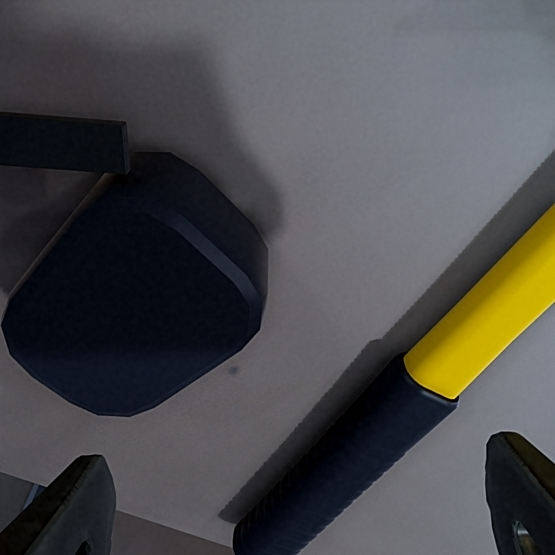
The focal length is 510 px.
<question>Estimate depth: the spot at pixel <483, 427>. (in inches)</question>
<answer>I'd say 8.7 in.</answer>
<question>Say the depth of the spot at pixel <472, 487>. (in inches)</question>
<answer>It's roughly 9.6 in from the lens.</answer>
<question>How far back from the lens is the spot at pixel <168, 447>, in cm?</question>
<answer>Roughly 22.6 cm.</answer>
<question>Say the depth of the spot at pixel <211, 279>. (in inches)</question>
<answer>Roughly 5.3 in.</answer>
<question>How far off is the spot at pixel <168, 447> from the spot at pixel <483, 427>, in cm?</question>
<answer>Just about 13.9 cm.</answer>
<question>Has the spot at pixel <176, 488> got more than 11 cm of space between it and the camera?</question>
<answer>Yep.</answer>
